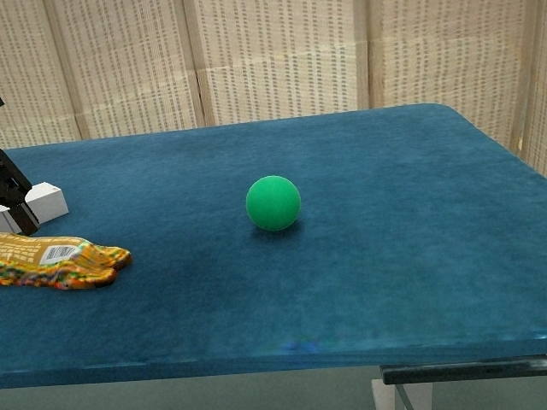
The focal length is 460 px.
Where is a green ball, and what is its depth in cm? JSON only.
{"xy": [268, 197], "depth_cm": 49.8}
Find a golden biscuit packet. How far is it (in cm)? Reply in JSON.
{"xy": [19, 252], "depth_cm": 49.5}
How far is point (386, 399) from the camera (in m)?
1.169
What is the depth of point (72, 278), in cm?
46.6
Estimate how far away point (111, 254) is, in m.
0.503
